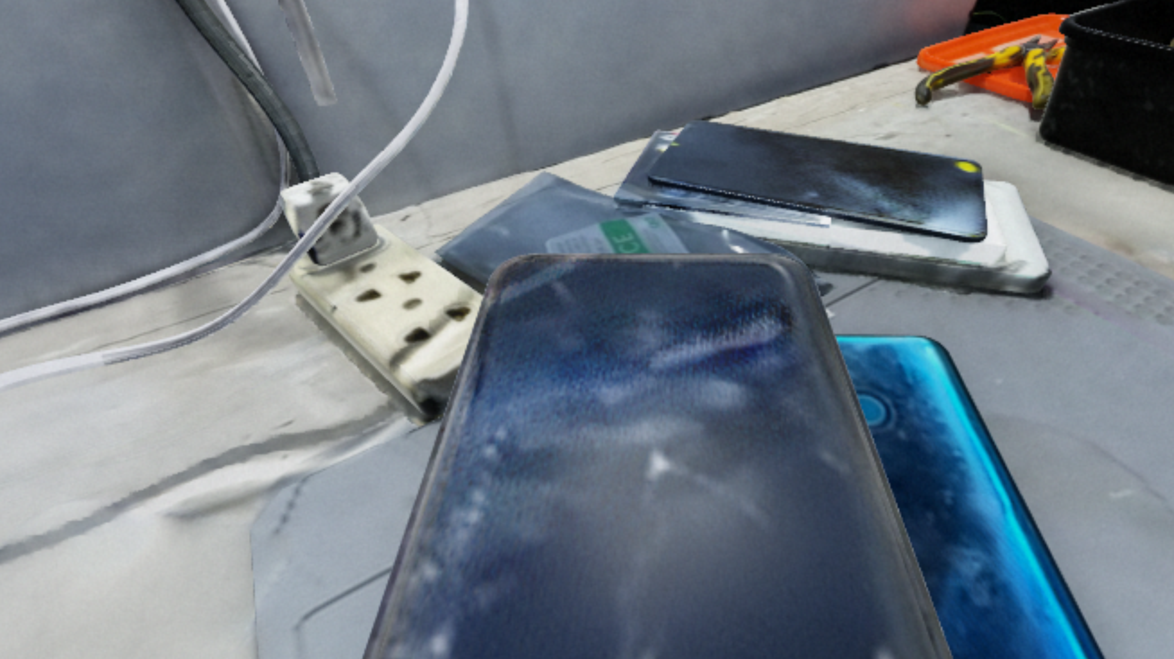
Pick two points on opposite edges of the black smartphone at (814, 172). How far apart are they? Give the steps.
Actual size ≈ 15.2 cm
Edges: (668, 146), (985, 204)
Apparent size = √((985 − 668)² + (204 − 146)²) = 322 px
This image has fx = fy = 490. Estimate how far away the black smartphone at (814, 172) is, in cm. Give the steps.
Distance = focal length × actual size / apparent size = 490 × 15.2 / 322 = 23.1 cm
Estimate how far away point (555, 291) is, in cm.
12.6
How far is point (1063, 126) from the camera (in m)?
0.295
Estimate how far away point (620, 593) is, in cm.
7.7
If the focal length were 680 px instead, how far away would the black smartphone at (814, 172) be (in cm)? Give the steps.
Distance = focal length × actual size / apparent size = 680 × 15.2 / 322 = 32.1 cm
